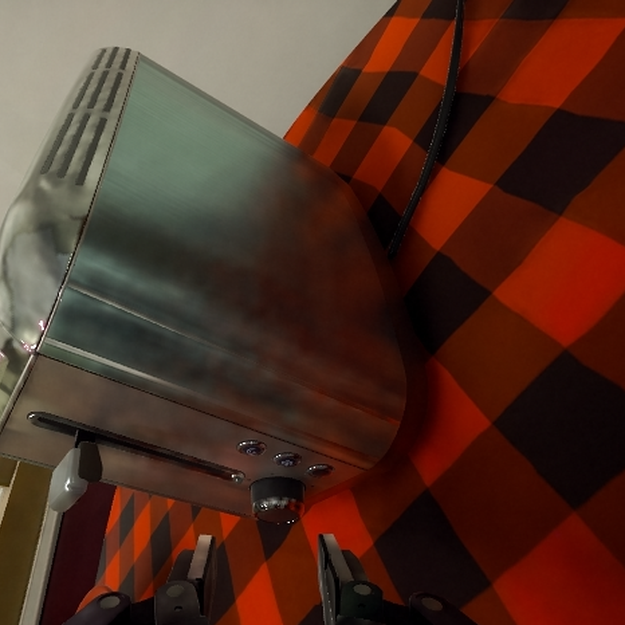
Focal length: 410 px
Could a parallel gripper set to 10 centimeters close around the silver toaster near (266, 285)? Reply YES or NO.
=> NO.
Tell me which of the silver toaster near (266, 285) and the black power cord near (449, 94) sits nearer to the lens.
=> The silver toaster.
